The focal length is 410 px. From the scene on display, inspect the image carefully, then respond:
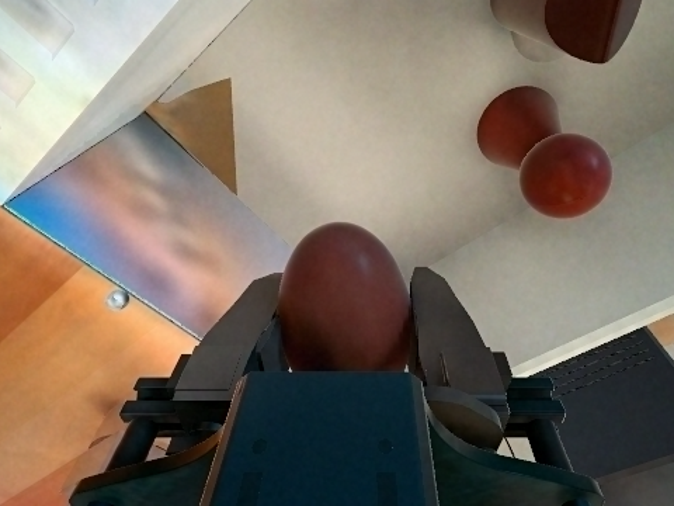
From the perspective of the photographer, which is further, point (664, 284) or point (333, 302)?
point (664, 284)

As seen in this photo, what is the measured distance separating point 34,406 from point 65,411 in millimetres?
12

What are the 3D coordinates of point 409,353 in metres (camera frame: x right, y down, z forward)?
(0.021, 0.029, 0.115)

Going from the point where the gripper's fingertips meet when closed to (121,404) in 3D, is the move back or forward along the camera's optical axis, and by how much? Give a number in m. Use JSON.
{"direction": "forward", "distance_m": 0.045}

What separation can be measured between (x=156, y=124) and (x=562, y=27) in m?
0.176

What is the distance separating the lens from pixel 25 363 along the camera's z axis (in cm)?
16.6

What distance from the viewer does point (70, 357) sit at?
0.163 m

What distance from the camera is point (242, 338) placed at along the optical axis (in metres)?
0.100

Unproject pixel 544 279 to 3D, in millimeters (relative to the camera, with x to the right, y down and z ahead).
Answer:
(94, 12, 177)

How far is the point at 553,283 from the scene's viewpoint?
172 millimetres

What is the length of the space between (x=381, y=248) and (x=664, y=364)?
0.508 metres

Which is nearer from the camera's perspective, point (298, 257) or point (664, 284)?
point (298, 257)

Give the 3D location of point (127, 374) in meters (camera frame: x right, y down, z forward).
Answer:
(-0.082, 0.048, 0.168)

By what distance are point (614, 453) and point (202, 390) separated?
1.643 ft

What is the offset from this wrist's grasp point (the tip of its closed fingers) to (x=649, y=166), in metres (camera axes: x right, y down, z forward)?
(0.141, -0.052, 0.045)

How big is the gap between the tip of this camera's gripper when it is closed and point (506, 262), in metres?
0.107

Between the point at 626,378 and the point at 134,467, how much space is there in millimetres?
546

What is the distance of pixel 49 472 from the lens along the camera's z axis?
216mm

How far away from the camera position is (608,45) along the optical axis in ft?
0.340

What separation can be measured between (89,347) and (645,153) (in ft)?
0.837

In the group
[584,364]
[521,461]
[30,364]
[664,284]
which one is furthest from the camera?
[584,364]

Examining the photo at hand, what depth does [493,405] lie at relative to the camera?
0.082 m

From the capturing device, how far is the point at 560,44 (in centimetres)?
11.2

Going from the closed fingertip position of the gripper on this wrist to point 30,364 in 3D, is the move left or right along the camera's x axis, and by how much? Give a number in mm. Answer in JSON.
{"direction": "left", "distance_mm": 122}

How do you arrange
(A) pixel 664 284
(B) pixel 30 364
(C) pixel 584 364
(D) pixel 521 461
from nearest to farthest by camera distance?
(D) pixel 521 461 < (A) pixel 664 284 < (B) pixel 30 364 < (C) pixel 584 364

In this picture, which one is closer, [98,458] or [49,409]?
[98,458]

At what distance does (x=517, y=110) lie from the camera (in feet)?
0.562
